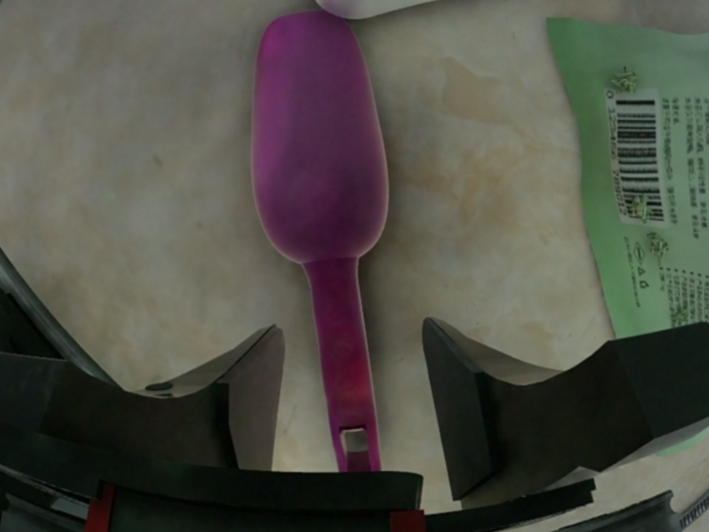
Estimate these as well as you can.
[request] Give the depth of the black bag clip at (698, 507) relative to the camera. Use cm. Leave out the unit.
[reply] 20
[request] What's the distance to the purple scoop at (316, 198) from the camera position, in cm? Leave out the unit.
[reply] 13
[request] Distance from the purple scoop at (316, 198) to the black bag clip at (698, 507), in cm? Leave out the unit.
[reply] 43
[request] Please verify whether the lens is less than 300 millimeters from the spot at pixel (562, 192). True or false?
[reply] True
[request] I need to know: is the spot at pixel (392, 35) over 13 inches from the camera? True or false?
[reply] False
